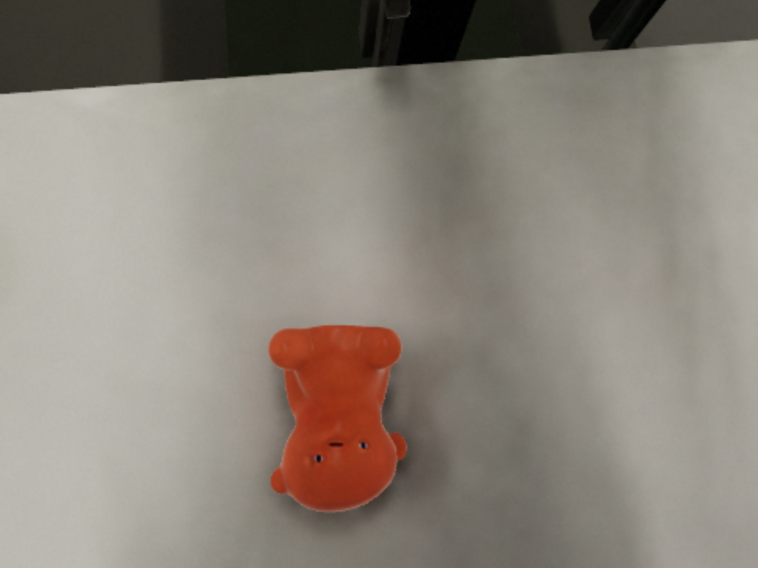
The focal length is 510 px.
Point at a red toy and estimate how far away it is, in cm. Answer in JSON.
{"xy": [359, 451], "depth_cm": 21.8}
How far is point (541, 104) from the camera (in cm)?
30.5
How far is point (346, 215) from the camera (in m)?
0.284
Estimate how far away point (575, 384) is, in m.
0.262
